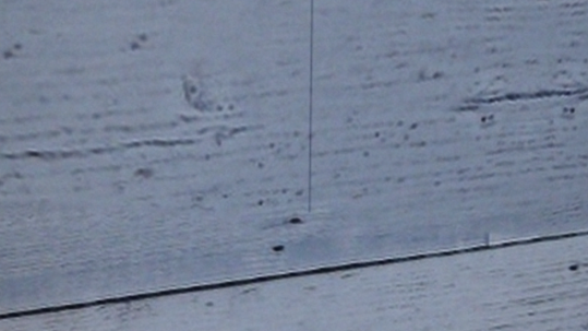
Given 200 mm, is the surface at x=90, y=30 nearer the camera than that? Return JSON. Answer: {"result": false}
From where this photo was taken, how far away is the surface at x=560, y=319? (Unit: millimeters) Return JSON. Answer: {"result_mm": 438}
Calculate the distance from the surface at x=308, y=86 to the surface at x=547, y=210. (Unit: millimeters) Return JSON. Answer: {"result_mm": 107}
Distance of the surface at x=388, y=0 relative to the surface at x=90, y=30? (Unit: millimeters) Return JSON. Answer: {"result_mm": 95}
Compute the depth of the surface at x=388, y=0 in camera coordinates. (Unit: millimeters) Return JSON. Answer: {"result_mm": 373}
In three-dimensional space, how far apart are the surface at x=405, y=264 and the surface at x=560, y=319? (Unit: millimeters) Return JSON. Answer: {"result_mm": 73}
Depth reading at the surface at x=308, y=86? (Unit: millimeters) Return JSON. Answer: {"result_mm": 373}
